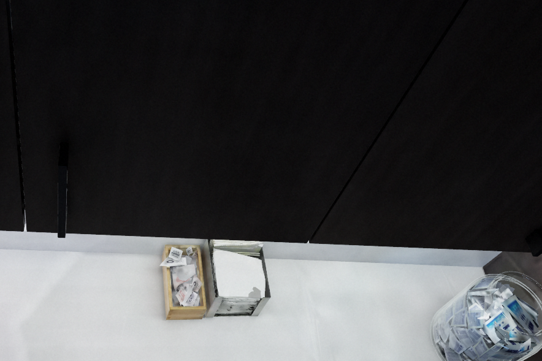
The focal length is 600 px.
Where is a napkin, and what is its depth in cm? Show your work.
Pixel: (242, 270)
Edges: (215, 272), (264, 274)
Size in pixels = √((264 - 215)² + (274 - 272)²) = 49 px
Actual size ≈ 12.1 cm
Distance from the camera = focal length × actual size / size in pixels = 600 × 12.1 / 49 = 148.2 cm
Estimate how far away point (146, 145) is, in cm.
70.0
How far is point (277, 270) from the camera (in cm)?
161.1
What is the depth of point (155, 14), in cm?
55.0
